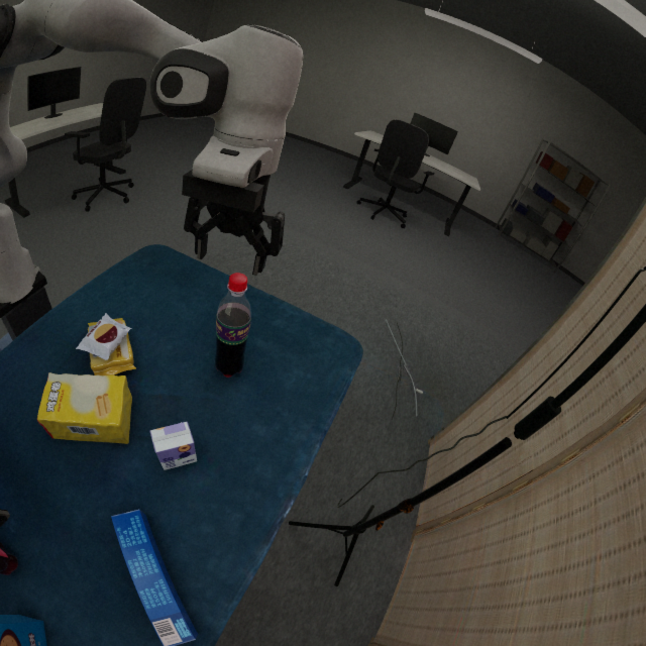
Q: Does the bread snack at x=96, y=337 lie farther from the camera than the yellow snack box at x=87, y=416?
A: yes
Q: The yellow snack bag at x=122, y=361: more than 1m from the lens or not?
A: no
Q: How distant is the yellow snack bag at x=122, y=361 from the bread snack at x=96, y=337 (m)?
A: ~0.07m
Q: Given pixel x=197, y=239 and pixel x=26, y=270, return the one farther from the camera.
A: pixel x=26, y=270
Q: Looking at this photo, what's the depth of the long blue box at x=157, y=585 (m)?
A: ~0.30m
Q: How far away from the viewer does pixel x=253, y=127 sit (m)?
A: ~0.30m
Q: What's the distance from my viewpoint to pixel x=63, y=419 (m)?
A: ~0.39m
